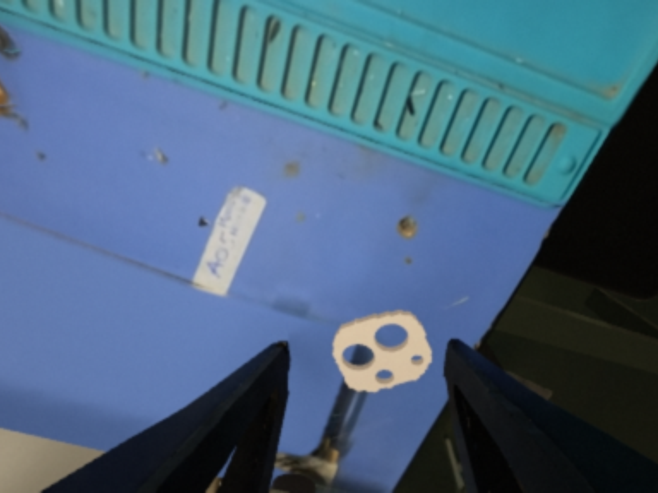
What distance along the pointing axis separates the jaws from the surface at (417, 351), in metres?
Around 0.005 metres.
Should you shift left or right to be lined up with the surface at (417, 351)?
Right.
